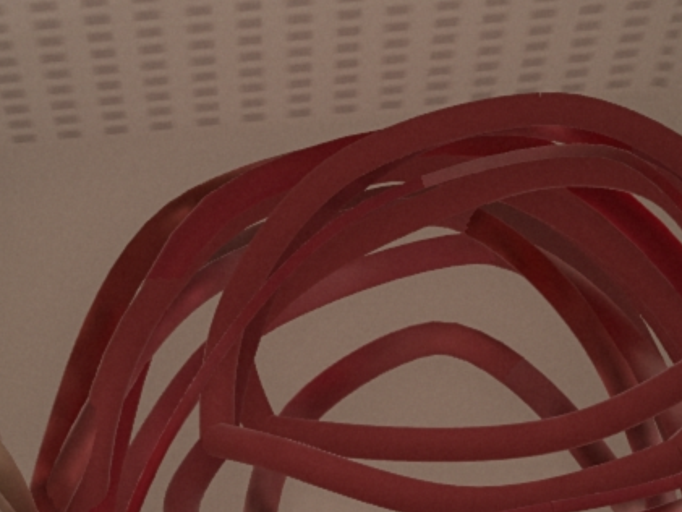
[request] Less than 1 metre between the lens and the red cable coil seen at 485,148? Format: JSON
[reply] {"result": true}
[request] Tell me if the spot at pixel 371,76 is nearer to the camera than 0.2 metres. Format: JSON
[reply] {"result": false}
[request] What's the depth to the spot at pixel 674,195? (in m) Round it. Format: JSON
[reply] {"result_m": 0.47}
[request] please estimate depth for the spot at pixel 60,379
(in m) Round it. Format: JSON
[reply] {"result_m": 0.50}
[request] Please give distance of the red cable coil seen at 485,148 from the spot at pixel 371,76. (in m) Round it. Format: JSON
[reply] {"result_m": 0.03}
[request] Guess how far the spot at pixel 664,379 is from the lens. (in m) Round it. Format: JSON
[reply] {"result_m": 0.46}
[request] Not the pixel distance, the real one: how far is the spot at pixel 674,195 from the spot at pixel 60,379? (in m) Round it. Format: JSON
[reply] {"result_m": 0.12}
